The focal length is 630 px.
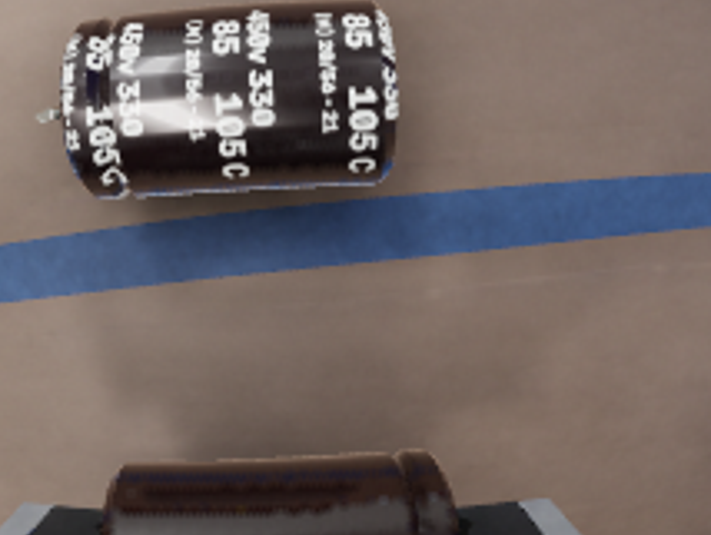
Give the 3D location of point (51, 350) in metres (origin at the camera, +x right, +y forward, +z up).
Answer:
(-0.055, 0.105, -0.015)

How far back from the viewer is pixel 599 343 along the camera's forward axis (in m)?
0.114

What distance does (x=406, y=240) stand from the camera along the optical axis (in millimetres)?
105

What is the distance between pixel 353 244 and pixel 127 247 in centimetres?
3.8

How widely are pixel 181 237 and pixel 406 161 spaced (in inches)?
1.54

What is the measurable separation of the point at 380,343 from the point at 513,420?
1.22 inches

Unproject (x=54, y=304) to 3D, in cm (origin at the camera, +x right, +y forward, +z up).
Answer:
(-5.3, 10.3, -0.6)

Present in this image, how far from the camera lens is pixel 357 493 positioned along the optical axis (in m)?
0.079

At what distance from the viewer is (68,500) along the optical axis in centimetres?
11.2

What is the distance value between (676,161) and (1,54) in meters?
0.120

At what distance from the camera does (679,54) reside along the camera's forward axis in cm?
10.2

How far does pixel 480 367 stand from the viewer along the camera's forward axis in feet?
0.369

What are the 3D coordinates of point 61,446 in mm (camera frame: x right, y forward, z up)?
(-56, 109, -35)

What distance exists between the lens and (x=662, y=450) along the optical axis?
4.79 inches

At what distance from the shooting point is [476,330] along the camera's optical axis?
0.111m

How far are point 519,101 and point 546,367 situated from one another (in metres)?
0.048

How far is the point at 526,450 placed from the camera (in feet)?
0.387
